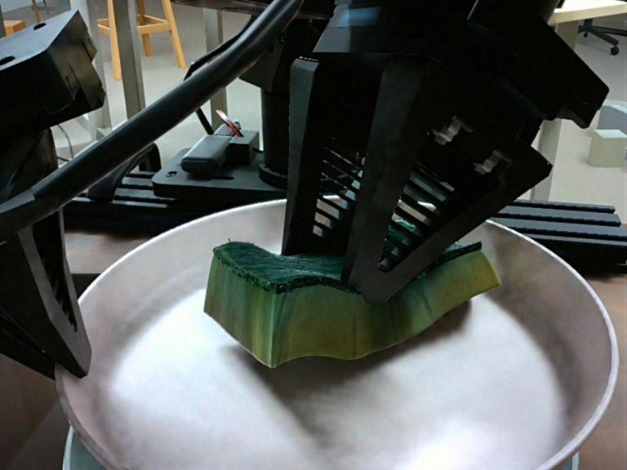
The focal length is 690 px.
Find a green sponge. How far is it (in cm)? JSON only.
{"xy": [259, 307], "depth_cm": 21.7}
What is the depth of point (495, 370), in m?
0.237
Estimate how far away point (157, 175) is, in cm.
45.2
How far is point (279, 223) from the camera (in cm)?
31.9
